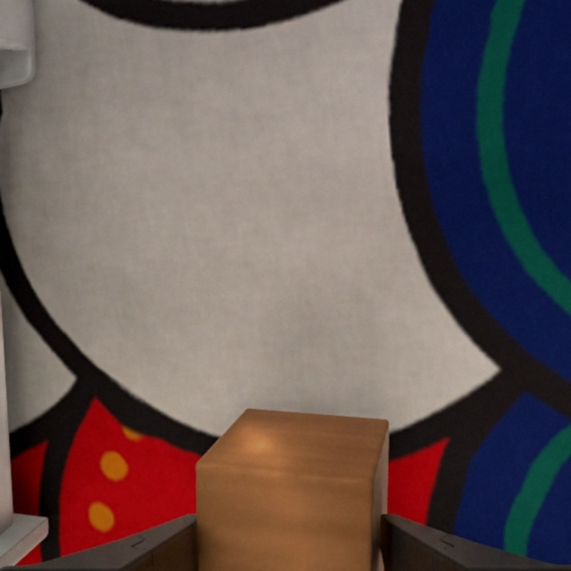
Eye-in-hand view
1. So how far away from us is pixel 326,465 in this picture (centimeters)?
~19.0 centimeters
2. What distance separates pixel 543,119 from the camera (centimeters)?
~22.6 centimeters
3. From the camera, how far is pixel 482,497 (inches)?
~9.9 inches
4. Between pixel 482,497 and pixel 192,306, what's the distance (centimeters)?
~12.9 centimeters
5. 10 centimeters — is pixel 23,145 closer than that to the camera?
no
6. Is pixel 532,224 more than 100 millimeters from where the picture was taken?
yes
